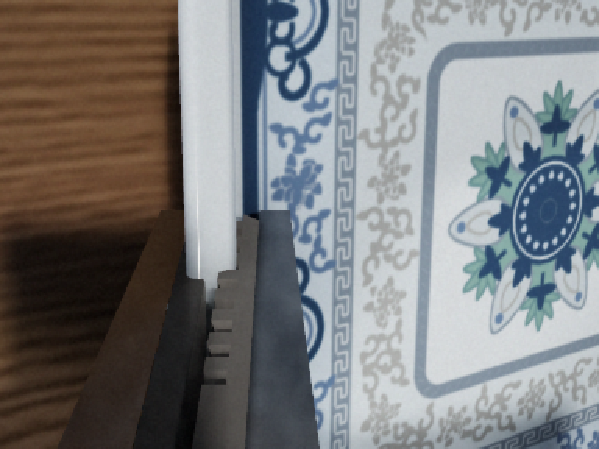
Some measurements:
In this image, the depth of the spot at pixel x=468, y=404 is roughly 5.5in.
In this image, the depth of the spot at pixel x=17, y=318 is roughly 5.5in.
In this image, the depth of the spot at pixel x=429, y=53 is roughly 4.7in.
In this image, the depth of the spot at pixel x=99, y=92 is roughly 5.5in.
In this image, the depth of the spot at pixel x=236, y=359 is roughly 2.8in.
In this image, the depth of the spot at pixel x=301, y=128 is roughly 4.3in.
